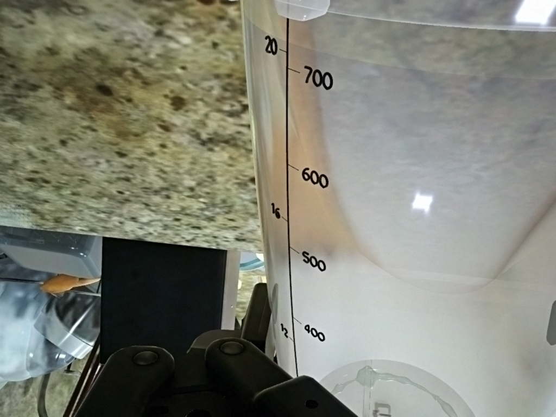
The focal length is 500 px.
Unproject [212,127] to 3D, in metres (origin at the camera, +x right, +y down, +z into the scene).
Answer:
(-0.035, -0.043, 0.267)

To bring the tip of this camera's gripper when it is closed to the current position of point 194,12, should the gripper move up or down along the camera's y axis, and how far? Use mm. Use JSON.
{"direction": "up", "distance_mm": 107}

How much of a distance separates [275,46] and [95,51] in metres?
0.17

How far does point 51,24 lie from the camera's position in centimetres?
20.9

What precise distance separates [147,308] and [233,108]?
0.33m

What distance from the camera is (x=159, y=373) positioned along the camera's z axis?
104 mm

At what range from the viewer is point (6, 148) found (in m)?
0.32

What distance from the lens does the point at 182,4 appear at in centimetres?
19.0

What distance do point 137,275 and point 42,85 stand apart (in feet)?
0.95

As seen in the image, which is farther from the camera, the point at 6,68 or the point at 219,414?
the point at 6,68

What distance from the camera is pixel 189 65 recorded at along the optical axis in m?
0.22

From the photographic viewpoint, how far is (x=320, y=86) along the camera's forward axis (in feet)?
0.25

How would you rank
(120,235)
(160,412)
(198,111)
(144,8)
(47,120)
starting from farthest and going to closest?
(120,235) → (47,120) → (198,111) → (144,8) → (160,412)

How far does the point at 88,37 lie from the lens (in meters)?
0.21

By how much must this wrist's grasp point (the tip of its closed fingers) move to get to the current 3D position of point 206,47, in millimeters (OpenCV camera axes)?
(-73, -99, 43)

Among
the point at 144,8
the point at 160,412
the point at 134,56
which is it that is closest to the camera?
the point at 160,412

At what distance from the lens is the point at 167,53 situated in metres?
0.22

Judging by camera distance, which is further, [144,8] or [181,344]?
[181,344]

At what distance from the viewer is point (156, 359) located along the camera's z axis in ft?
0.36

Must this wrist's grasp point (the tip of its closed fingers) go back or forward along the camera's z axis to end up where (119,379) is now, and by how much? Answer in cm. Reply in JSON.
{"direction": "back", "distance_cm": 6.6}

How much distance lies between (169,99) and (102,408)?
181mm

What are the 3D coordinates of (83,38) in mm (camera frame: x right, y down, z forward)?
(-84, -73, 215)

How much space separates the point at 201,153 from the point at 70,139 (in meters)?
0.08

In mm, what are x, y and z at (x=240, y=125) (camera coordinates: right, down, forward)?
(-20, -44, 262)

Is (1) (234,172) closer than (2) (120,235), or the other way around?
(1) (234,172)

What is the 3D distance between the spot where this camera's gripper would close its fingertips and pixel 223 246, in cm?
29.4

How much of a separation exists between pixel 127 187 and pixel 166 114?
0.358 ft
